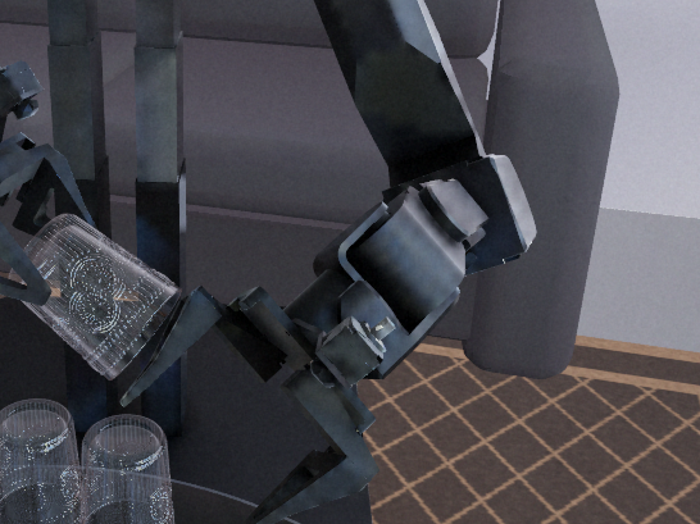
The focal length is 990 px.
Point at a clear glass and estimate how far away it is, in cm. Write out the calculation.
Location: (139, 456)
Edges: (81, 489), (171, 489)
Apparent size = 171 - 81 = 90 px
True size: about 7.3 cm
Distance = focal length * true size / apparent size = 990 * 7.3 / 90 = 80.3 cm
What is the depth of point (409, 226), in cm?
59.4
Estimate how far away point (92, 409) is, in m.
1.255
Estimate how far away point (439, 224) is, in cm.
63.9
